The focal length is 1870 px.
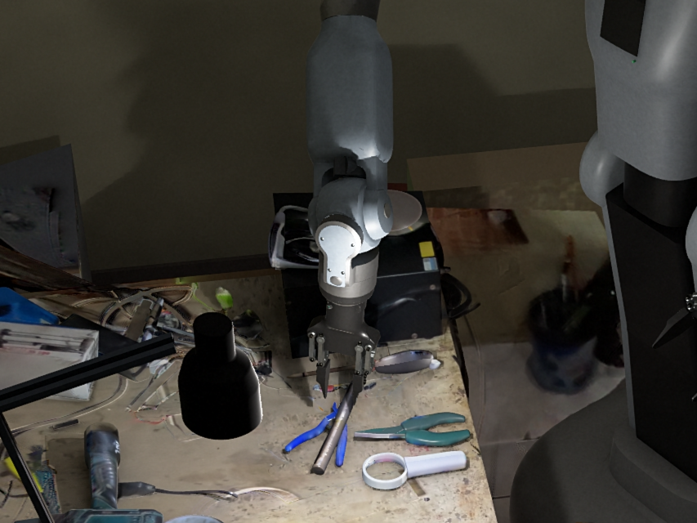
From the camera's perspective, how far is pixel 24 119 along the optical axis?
359.9cm

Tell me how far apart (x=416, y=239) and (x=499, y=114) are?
1067 millimetres

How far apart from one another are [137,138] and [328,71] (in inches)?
54.49

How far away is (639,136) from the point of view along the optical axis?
2436mm

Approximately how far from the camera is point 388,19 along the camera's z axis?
3.556m

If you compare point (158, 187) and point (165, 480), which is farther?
point (158, 187)

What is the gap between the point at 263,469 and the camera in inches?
98.11

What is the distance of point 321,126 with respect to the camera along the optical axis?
7.579 ft

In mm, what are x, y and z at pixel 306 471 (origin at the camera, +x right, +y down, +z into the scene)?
(-56, 279, 2484)

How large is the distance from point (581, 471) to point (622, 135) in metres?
0.718

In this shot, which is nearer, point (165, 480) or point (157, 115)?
point (165, 480)

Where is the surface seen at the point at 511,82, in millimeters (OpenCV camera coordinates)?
(319, -350, 3664)

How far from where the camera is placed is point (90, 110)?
360.2 centimetres

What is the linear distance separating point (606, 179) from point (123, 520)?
81.7cm

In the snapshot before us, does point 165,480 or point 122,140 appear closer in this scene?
point 165,480

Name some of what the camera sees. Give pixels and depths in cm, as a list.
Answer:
- green handled needle nose pliers (419, 426): 252.8 cm
- white magnifier (389, 477): 245.3 cm
- long grey rod (347, 399): 255.7 cm
- blue handled pliers (314, 432): 253.3 cm

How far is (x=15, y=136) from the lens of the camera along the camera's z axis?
3.617 meters

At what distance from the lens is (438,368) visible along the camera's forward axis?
2650mm
